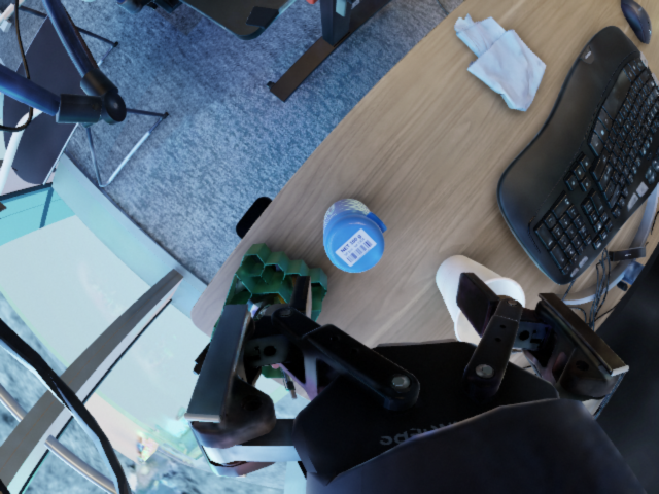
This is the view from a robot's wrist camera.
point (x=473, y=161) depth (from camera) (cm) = 32.1
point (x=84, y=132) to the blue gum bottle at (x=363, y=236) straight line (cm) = 147.5
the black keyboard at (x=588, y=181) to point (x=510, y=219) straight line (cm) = 14.5
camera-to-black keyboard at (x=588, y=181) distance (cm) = 28.3
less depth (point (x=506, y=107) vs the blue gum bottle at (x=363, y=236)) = blue gum bottle at (x=363, y=236)
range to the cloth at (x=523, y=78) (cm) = 26.9
